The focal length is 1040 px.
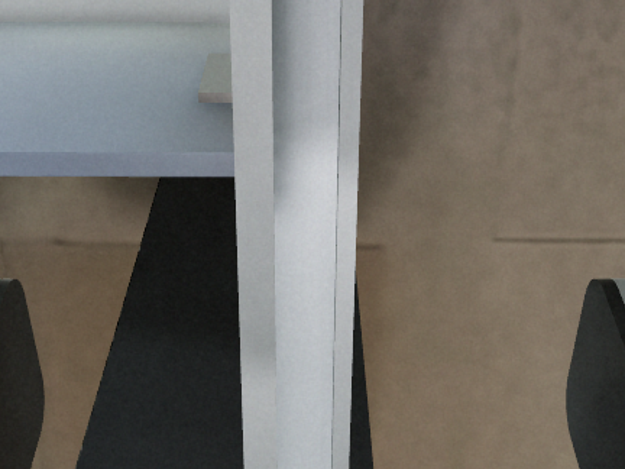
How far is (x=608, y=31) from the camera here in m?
0.985

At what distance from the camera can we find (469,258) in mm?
1096

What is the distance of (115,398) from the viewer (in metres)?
0.494

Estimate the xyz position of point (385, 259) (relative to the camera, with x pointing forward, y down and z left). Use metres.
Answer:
(1.096, 0.027, -0.077)

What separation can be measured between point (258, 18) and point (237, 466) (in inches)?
14.82

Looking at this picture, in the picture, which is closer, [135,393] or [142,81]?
[142,81]

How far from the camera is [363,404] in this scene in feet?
1.835

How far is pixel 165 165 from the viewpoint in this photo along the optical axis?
352 millimetres

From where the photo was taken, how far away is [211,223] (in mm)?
681

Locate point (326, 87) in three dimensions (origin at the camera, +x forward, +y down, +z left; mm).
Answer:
(172, -24, -2)

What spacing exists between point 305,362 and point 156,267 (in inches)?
16.69

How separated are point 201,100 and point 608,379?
30.3 cm

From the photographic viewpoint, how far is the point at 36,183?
41.42 inches

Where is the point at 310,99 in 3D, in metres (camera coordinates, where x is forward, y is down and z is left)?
(0.173, -0.022, 0.000)

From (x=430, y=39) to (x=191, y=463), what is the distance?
61.3cm

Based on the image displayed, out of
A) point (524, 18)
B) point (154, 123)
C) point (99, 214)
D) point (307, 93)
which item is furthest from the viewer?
point (99, 214)

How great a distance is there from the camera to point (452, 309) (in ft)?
3.689

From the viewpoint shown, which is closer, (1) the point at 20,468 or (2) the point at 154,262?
(1) the point at 20,468

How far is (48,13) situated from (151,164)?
0.168m

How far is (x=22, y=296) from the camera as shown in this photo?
4.45 inches

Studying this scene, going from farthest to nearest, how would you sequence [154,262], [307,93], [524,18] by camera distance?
[524,18]
[154,262]
[307,93]

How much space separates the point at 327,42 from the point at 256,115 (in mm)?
36

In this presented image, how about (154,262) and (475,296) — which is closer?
(154,262)
